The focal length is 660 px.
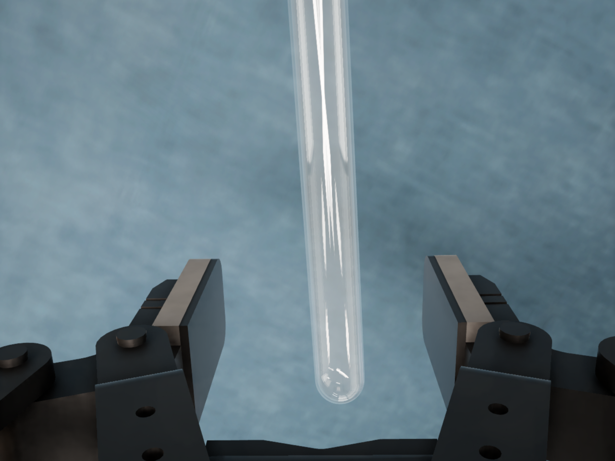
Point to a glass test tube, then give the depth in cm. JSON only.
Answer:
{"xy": [333, 119], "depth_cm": 22.0}

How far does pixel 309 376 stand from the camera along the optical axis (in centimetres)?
27.4

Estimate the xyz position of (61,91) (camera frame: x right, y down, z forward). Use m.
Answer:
(-0.088, -0.050, 0.238)

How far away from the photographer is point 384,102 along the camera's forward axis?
237 mm

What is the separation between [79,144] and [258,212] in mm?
70

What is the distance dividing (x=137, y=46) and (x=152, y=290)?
0.12 meters

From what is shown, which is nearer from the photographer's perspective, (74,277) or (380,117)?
(380,117)

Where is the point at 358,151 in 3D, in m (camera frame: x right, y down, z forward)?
(0.019, -0.029, 0.243)

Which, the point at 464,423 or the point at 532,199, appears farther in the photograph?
the point at 532,199

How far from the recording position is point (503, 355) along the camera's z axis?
10.6 cm

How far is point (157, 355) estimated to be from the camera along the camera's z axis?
0.355ft

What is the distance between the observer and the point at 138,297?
0.866 feet

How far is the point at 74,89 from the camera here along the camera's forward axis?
9.35 inches

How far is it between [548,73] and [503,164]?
1.39 inches

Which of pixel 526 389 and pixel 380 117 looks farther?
pixel 380 117

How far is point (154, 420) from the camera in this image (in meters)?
0.08

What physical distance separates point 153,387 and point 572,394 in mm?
65

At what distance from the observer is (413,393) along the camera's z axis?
276mm
